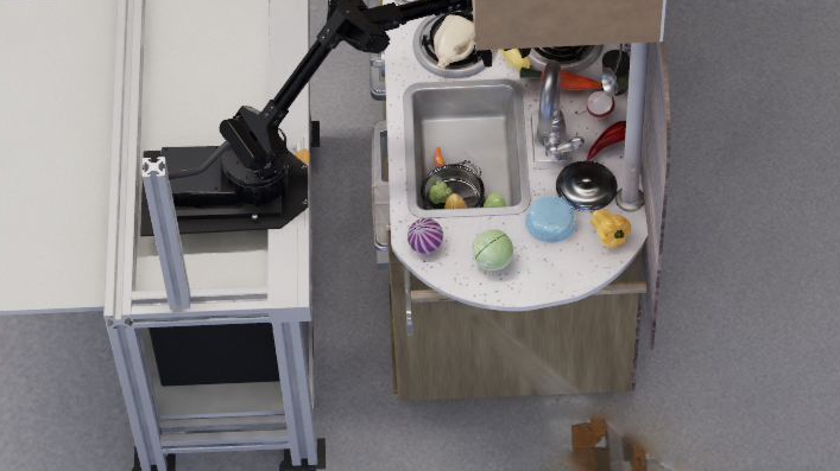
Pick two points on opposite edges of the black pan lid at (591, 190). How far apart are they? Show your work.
Physical size: about 9.0 cm
Opposite edges: (567, 166), (606, 205)
Size in pixels = sqrt((606 - 567)^2 + (205 - 166)^2) = 55 px
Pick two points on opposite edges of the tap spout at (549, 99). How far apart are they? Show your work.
Physical size: about 11.2 cm
Opposite edges: (548, 135), (551, 60)
Size in pixels = sqrt((551 - 548)^2 + (135 - 60)^2) = 75 px
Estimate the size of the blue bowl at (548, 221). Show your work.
Physical size: about 7.4 cm
Opposite edges: (533, 203), (567, 237)
Size in pixels = sqrt((567 - 533)^2 + (237 - 203)^2) = 48 px
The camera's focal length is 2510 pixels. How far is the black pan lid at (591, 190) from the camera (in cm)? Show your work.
Distance = focal length * physical size / size in pixels = 2510 * 9.0 / 55 = 410.7 cm
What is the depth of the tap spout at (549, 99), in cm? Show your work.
Distance = focal length * physical size / size in pixels = 2510 * 11.2 / 75 = 374.8 cm
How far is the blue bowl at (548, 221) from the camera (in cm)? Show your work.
Distance = focal length * physical size / size in pixels = 2510 * 7.4 / 48 = 387.0 cm
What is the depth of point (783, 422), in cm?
424.5
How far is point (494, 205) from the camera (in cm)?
392.7
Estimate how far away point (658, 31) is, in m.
3.484
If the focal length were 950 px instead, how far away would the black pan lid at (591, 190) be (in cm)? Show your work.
Distance = focal length * physical size / size in pixels = 950 * 9.0 / 55 = 155.5 cm
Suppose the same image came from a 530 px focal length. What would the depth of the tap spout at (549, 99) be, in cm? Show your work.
Distance = focal length * physical size / size in pixels = 530 * 11.2 / 75 = 79.1 cm
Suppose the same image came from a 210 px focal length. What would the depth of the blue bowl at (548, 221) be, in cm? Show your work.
Distance = focal length * physical size / size in pixels = 210 * 7.4 / 48 = 32.4 cm
